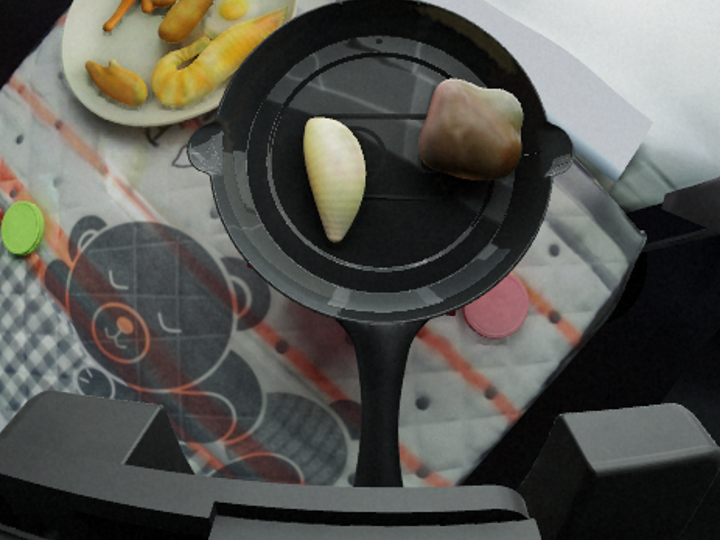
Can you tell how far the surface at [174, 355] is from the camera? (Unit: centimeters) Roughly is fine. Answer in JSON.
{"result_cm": 32}
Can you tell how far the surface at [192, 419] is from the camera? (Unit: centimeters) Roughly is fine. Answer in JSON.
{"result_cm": 32}
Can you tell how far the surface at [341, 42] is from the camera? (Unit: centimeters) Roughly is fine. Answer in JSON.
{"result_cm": 23}
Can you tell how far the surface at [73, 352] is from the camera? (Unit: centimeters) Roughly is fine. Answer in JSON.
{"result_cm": 32}
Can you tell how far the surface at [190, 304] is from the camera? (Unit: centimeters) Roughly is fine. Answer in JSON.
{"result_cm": 32}
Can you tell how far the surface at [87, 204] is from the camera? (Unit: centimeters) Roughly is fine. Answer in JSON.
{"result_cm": 33}
